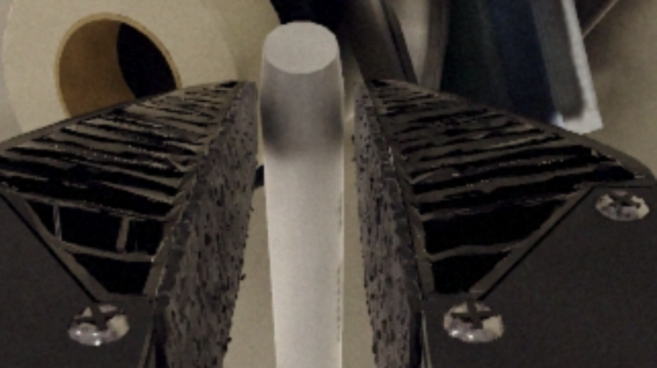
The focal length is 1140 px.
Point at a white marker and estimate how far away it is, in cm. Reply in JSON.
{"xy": [299, 125], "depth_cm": 15.0}
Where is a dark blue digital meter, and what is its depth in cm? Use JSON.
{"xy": [529, 5], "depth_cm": 17.4}
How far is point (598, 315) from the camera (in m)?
0.09
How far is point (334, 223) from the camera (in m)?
0.17
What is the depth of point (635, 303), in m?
0.09
